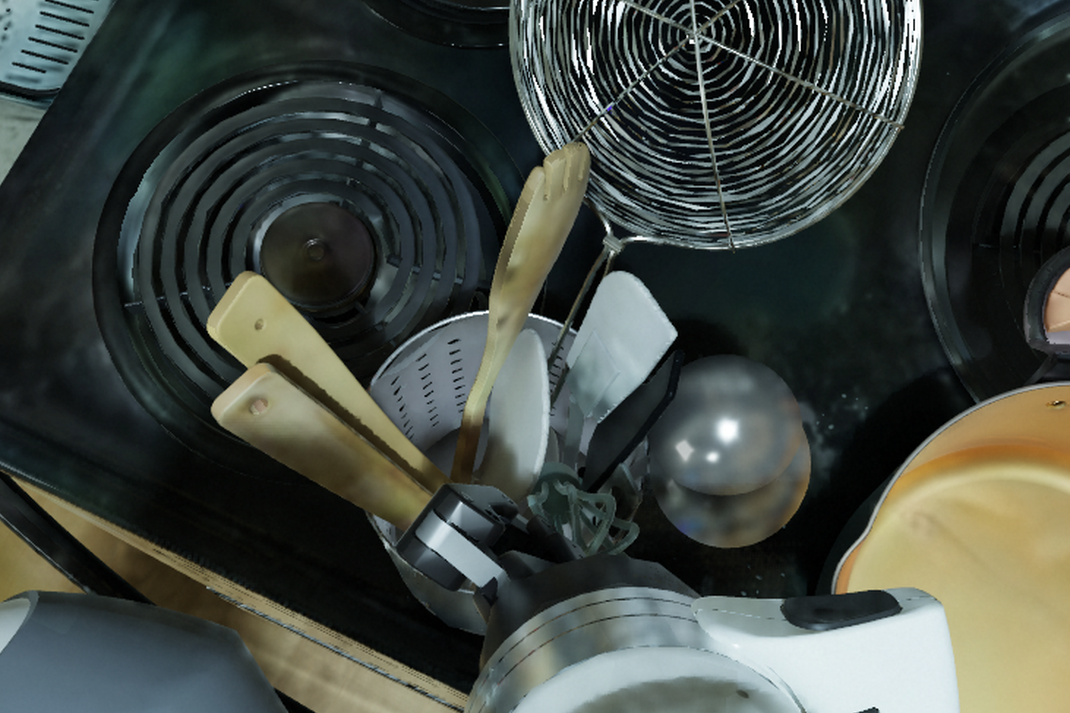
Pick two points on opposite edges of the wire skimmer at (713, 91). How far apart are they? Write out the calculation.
Real size ≈ 14.8 cm
Edge pixels: (525, 114), (920, 67)
Size in the image = √((920 − 525)² + (114 − 67)²) = 398 px
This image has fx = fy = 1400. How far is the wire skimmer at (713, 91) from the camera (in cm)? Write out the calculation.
Distance from the camera = focal length × real size / size in the image = 1400 × 14.8 / 398 = 52.1 cm
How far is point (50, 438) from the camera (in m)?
0.737
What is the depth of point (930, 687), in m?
0.359
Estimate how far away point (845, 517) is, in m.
0.771
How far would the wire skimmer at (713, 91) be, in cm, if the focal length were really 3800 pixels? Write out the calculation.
Distance from the camera = focal length × real size / size in the image = 3800 × 14.8 / 398 = 141.3 cm
